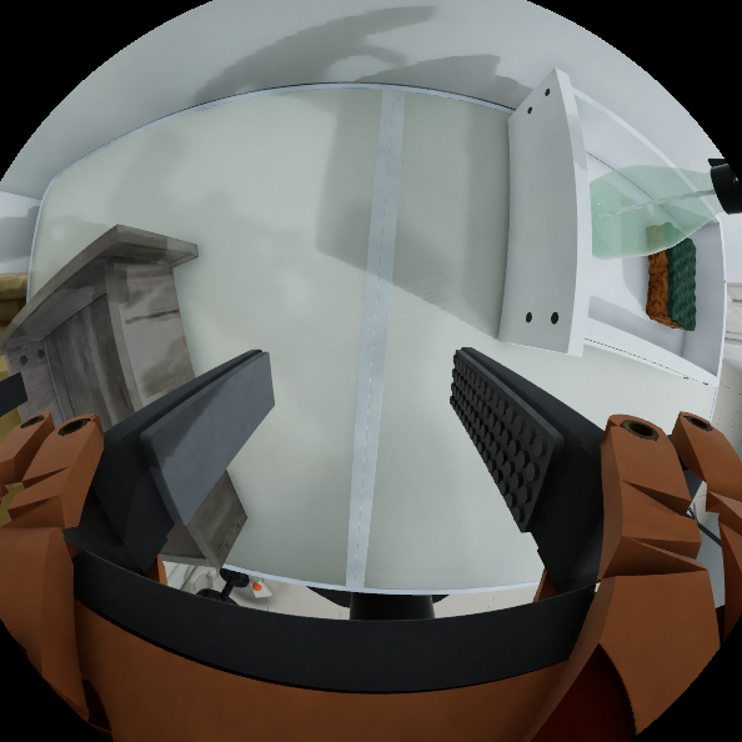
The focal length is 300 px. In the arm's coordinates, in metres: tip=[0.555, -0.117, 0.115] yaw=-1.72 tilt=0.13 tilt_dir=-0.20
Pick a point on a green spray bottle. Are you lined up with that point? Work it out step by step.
Green spray bottle: pixel (620, 197)
Going straight down, the gripper lands at: (369, 346)
Offset right in the picture: about 0.182 m
Offset up in the picture: about 0.126 m
Picture right, in the arm's axes = (cos(yaw), sin(yaw)) = (cos(-1.72), sin(-1.72)) = (-0.149, -0.989)
Picture up, in the arm's axes = (-sin(yaw), cos(yaw)) = (0.989, -0.149)
Move = offset right * picture right + offset up * picture up = 0.182 * (-0.149, -0.989) + 0.126 * (0.989, -0.149) = (0.097, -0.199) m
Target = tip + move = (0.555, -0.117) + (0.097, -0.199) = (0.652, -0.316) m
Length of the move = sqrt(0.097^2 + (-0.199)^2) = 0.221 m
Lined up (within 0.02 m)? 0.221 >= 0.02, so no
